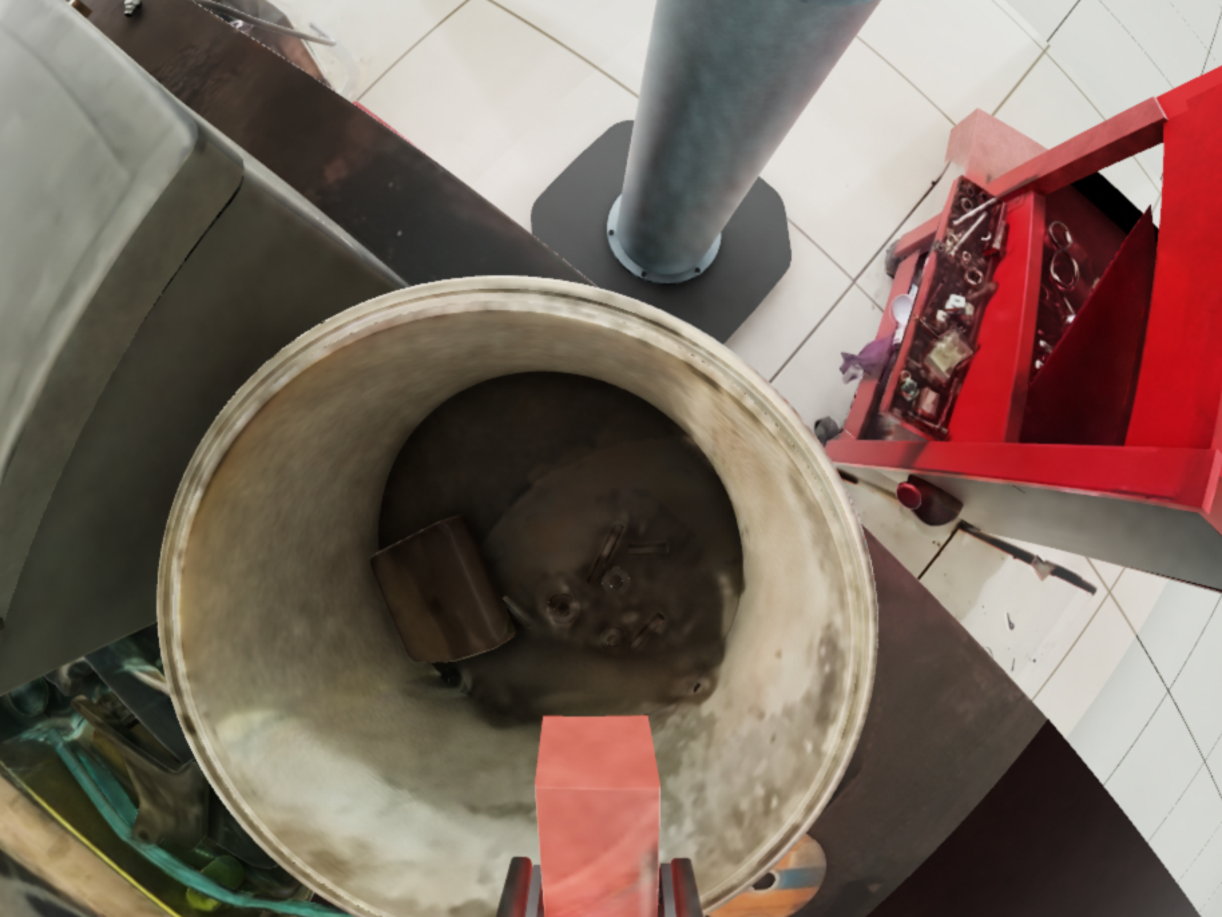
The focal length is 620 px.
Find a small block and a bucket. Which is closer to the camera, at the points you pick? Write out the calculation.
Small block: at (464, 610), depth: about 26.8 cm
Bucket: at (252, 539), depth: about 17.0 cm
Comparison: 17.0 < 26.8
Answer: bucket
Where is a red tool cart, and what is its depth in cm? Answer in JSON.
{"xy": [1019, 423], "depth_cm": 58.7}
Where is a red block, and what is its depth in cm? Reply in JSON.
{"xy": [582, 828], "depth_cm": 9.0}
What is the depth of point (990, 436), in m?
0.608
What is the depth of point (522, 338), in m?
0.171
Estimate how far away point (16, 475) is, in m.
0.096
